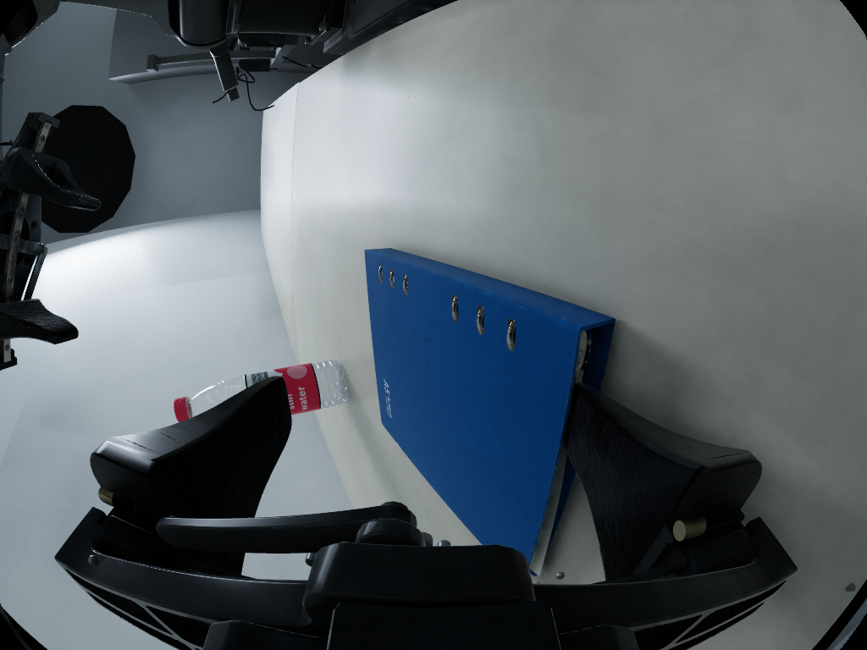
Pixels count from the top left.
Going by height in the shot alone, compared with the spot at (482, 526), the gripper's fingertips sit higher.
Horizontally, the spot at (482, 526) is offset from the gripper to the right.
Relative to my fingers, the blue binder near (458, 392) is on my right.
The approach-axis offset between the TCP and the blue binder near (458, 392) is 4.7 cm.
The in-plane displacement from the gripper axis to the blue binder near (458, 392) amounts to 1.4 cm to the right and 2.3 cm down.
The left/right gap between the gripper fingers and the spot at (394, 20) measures 2.7 cm to the left.
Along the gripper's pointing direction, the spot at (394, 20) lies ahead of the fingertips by 15.9 cm.
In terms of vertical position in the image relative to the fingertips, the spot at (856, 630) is further down.
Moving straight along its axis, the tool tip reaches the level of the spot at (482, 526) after 2.5 cm.
